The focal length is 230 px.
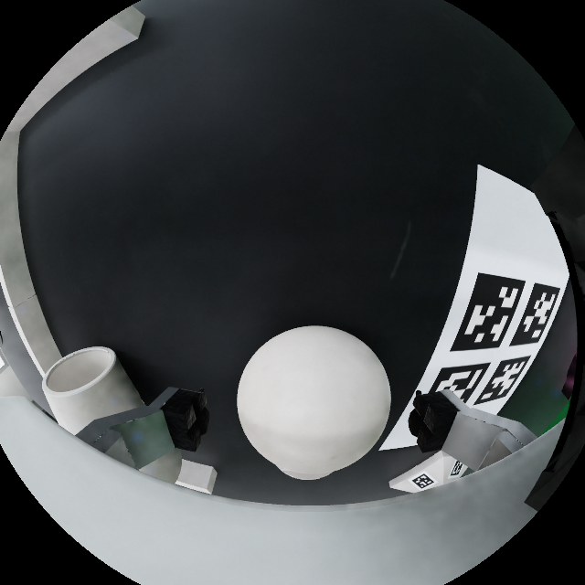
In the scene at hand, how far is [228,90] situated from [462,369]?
0.631 feet

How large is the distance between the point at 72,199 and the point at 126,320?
0.268 ft

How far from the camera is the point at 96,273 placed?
98 mm

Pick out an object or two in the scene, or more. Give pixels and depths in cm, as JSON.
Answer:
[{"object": "white light bulb", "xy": [283, 409], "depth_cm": 5.6}]

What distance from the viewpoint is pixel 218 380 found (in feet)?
0.398

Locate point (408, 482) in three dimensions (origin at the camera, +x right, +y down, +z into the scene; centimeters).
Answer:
(13.1, 21.5, 17.0)

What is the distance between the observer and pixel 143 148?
7.1 centimetres

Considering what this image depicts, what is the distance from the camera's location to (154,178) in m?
0.077

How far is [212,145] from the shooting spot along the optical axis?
7.2 centimetres

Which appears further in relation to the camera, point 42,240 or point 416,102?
point 42,240

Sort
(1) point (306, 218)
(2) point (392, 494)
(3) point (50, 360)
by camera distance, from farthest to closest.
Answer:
(2) point (392, 494) → (3) point (50, 360) → (1) point (306, 218)

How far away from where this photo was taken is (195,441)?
0.061 meters

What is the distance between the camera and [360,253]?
0.286 ft

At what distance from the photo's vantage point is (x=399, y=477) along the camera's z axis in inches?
7.13

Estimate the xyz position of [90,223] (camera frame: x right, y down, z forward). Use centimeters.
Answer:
(-11.0, -3.8, 8.5)

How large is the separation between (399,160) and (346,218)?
0.033m

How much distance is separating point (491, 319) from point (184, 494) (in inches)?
5.99
